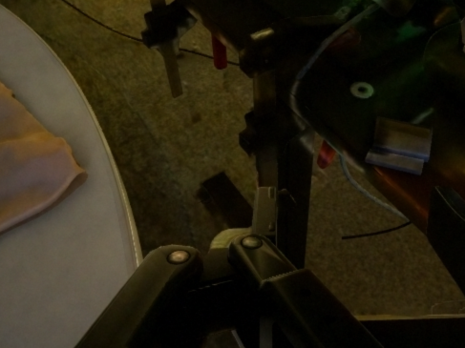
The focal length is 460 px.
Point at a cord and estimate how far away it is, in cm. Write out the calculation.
Position in the image: (312, 60)
Edges: (298, 71), (375, 2)
Span in the image = √((375 - 298)² + (71 - 2)²) = 103 px
Real span ≈ 8.7 cm
Depth = focal length × real span / span in the image = 460 × 8.7 / 103 = 38.9 cm
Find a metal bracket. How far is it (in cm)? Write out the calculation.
Position in the image: (389, 140)
Edges: (373, 138), (429, 152)
Span in the image = √((429 - 373)² + (152 - 138)²) = 58 px
Real span ≈ 4.0 cm
Depth = focal length × real span / span in the image = 460 × 4.0 / 58 = 31.7 cm
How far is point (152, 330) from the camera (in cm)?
9.0
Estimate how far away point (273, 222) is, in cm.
13.3
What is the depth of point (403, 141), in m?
0.327
